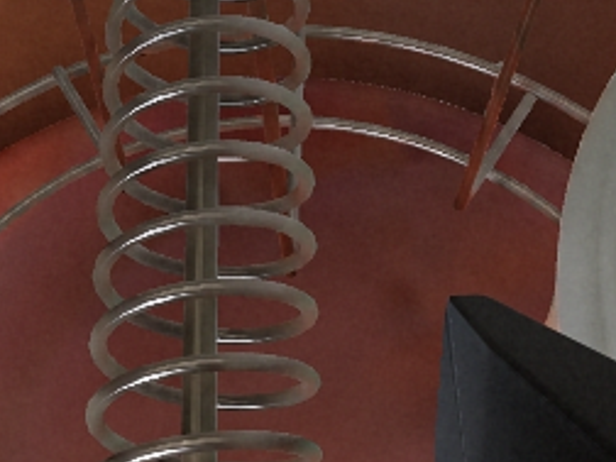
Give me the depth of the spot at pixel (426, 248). 27.2 centimetres
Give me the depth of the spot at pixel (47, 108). 28.7 centimetres
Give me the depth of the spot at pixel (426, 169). 27.6 centimetres
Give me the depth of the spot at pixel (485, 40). 29.6 centimetres
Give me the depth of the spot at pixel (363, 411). 25.6 centimetres
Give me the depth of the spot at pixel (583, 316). 12.4 centimetres
